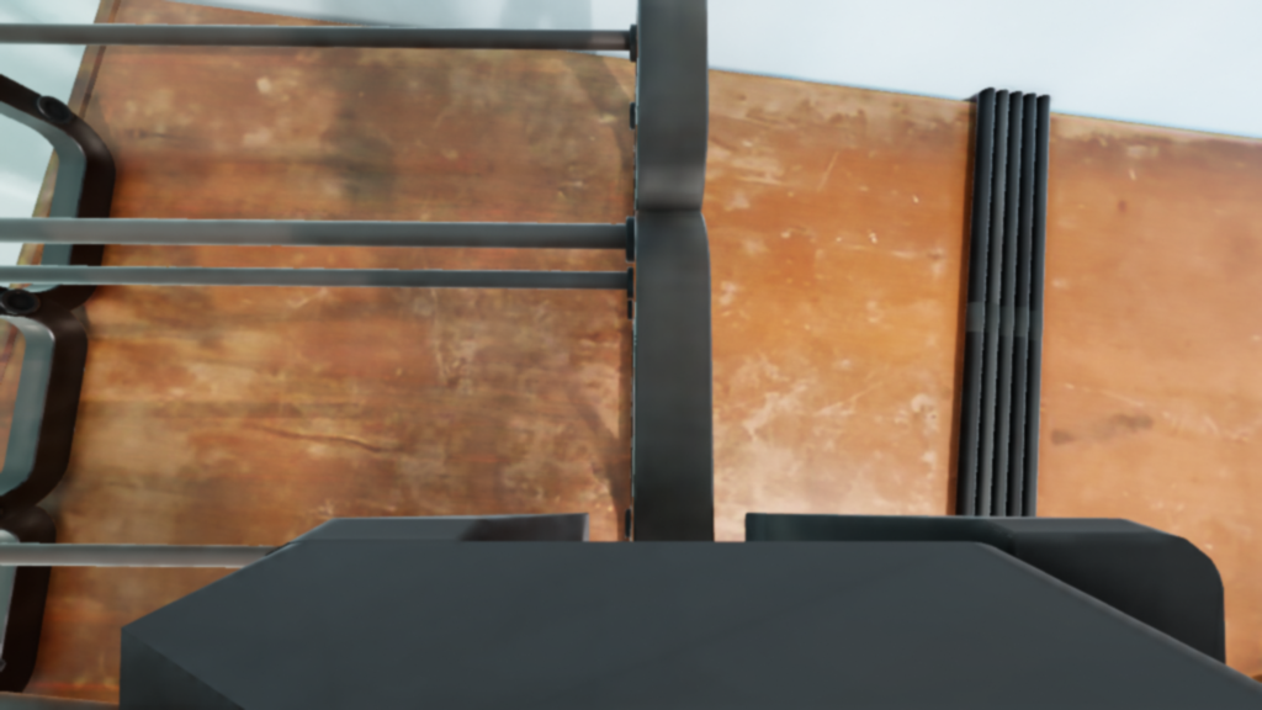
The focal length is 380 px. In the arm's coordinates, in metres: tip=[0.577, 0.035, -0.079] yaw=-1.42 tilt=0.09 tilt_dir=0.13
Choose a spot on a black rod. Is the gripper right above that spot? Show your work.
Black rod: at (90, 228)
Spot straight below the gripper: (663, 523)
Gap right in the image ≈ -0.222 m
Gap up in the image ≈ 0.105 m
Image right, in the arm's axes = (cos(yaw), sin(yaw)) = (cos(-1.42), sin(-1.42)) = (0.150, -0.989)
Image up, in the arm's axes = (-sin(yaw), cos(yaw)) = (0.989, 0.150)
Move = gap right * image right + gap up * image up = -0.222 * (0.150, -0.989) + 0.105 * (0.989, 0.150) = (0.071, 0.235) m
Target = tip + move = (0.577, 0.035) + (0.071, 0.235) = (0.648, 0.270) m
Length of the move = sqrt(0.071^2 + 0.235^2) = 0.245 m
Lined up (within 0.02 m)? 0.245 >= 0.02, so no
